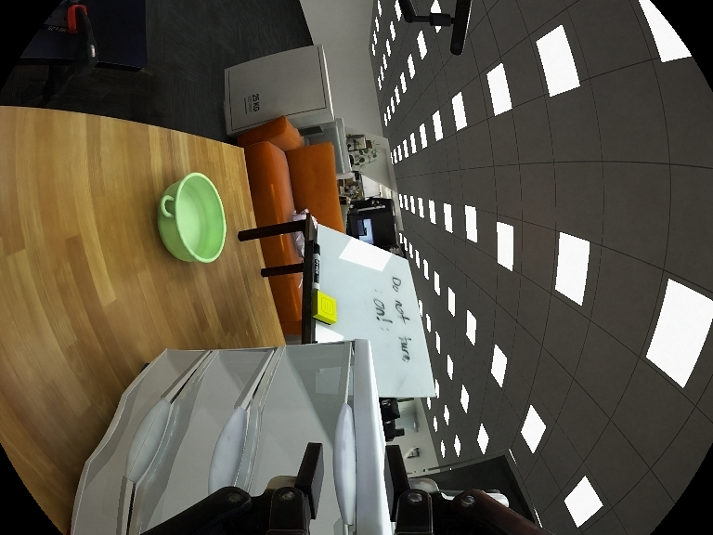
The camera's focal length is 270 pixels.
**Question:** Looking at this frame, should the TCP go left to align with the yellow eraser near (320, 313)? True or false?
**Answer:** True.

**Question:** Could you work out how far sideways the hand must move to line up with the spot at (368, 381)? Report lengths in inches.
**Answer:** That's 0.4 inches right.

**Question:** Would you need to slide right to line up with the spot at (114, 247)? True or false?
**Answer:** False.

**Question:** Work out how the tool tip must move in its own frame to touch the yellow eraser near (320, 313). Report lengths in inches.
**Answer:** Shift 2.4 inches left, 1.3 inches up and 14.2 inches forward.

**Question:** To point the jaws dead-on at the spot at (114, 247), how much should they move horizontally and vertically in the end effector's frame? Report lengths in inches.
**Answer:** In the end effector's frame, pointing the fingers straight at the spot at (114, 247) calls for a shift of 12.2 inches left and 5.1 inches up.

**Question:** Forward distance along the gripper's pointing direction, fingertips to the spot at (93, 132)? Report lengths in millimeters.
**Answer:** 69 millimeters ahead.

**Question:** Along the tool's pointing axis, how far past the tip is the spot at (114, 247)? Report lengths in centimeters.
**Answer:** Around 13.1 centimeters forward.

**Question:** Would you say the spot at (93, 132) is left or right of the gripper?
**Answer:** The spot at (93, 132)? left.

